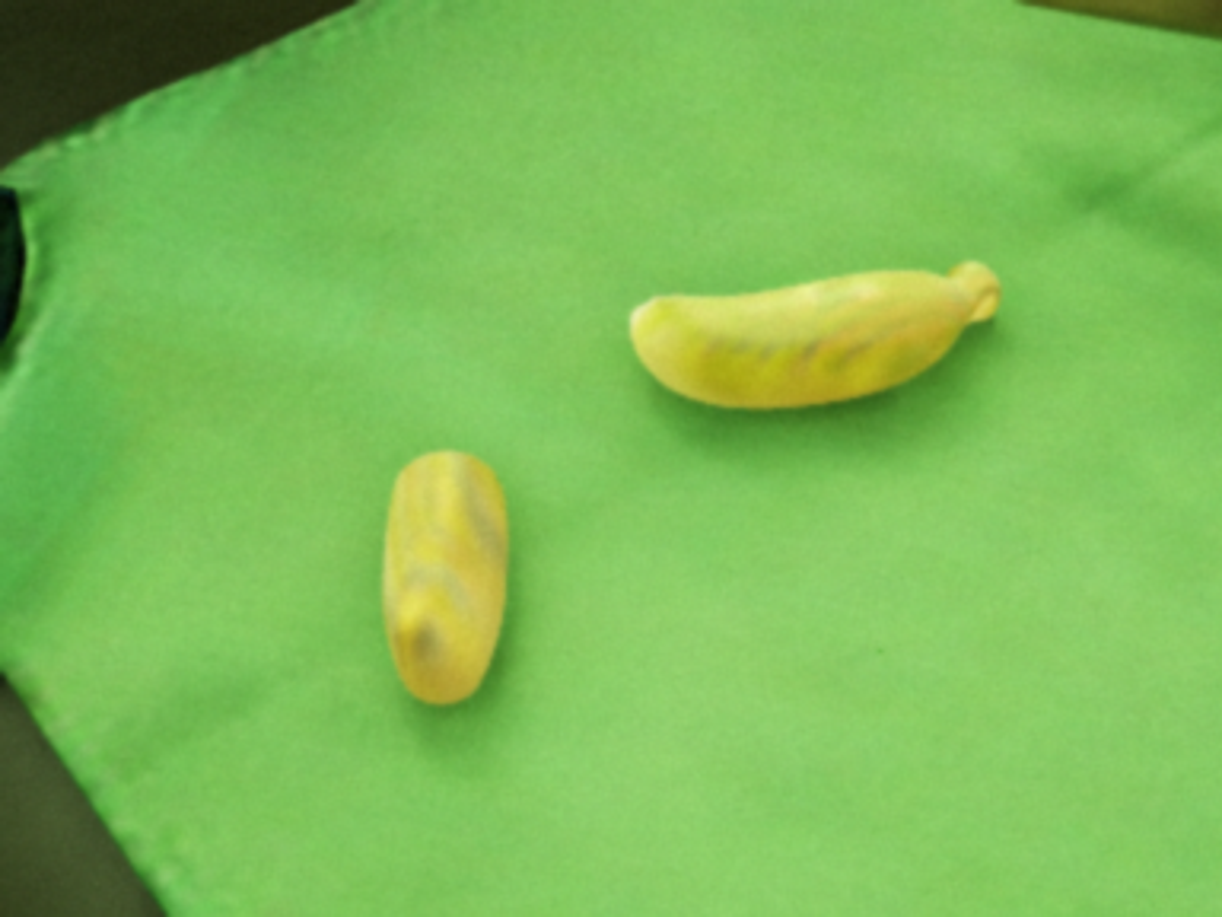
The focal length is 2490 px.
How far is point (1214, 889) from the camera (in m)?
0.361
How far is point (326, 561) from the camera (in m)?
0.406
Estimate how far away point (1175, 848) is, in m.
0.366
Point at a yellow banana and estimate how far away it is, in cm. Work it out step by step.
Pixel: (851, 345)
Edges: (643, 361), (966, 323)
Span in the image = sqrt((966 - 643)^2 + (361 - 323)^2) = 325 px
Physical span: about 5.6 cm
Depth = focal length * physical span / span in the image = 2490 * 5.6 / 325 = 42.9 cm
